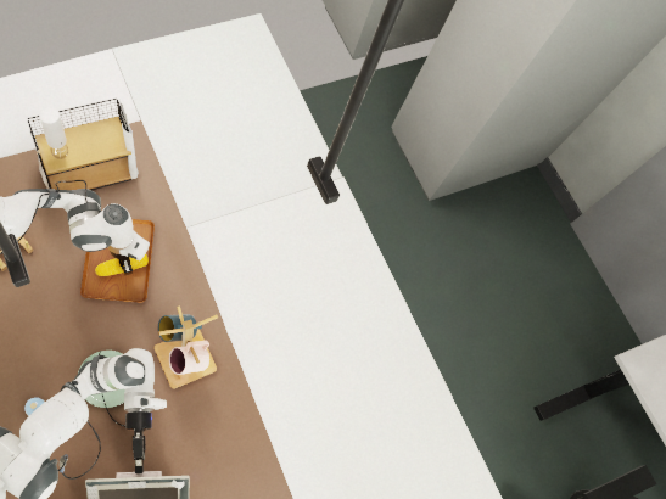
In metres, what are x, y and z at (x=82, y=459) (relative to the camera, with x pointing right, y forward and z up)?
(-0.754, 1.824, -0.630)

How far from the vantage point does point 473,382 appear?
3.048 meters

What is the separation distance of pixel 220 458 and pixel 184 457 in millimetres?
113

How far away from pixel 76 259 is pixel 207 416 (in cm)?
69.0

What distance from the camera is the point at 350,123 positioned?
3.843 feet

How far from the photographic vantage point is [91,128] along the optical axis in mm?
2136

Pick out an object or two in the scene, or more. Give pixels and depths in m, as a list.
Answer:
- two-tier storage rack (99,157): 2.096 m

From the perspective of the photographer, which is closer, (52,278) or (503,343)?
(52,278)

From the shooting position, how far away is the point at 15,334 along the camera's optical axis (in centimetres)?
193.8

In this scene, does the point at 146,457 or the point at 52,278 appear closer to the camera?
the point at 146,457

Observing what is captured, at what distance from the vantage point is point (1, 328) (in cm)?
193.6

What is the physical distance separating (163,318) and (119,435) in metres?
0.392

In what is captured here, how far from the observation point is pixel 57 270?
2.059 meters

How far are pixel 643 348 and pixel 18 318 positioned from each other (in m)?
2.183

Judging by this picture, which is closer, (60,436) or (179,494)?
(60,436)

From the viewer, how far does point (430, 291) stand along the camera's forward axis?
3.203m

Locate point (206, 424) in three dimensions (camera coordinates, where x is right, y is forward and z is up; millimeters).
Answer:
(-396, 1957, -548)

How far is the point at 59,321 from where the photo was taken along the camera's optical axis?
1.987m
